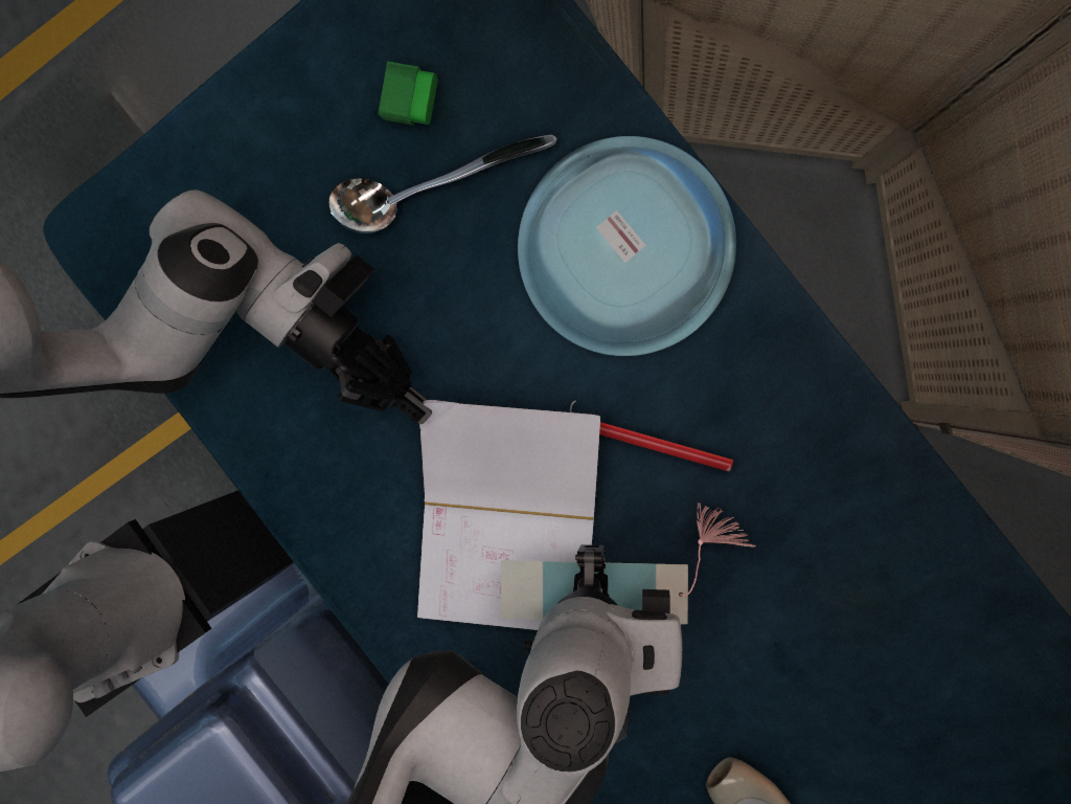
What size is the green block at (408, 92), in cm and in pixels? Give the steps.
Physical size ≈ 6.4 cm
Endpoints: (403, 123), (413, 66)
Size in pixels = √((413 - 403)² + (123 - 66)²) = 58 px
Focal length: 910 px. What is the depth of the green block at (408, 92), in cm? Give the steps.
Depth = focal length · physical size / size in pixels = 910 · 6.4 / 58 = 100.4 cm
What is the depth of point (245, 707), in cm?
118.0
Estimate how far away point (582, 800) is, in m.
0.708
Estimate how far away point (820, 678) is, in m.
1.067
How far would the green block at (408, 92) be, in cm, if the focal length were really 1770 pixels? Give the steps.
Depth = focal length · physical size / size in pixels = 1770 · 6.4 / 58 = 195.3 cm
